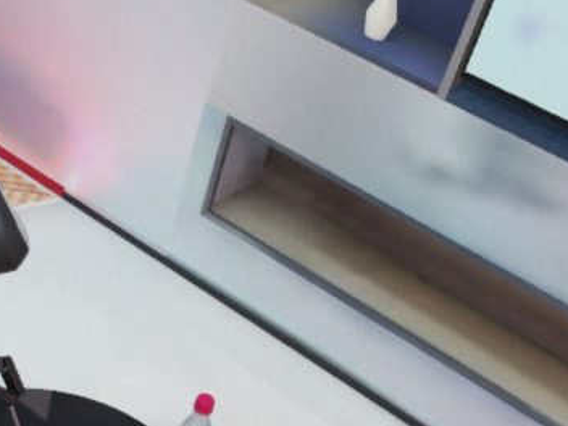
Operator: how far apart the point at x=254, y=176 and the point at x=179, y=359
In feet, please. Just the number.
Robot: 2
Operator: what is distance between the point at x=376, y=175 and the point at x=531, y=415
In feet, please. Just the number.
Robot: 2
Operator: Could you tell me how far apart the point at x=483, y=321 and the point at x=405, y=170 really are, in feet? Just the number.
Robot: 2
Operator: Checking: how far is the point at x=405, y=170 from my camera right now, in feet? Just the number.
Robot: 8
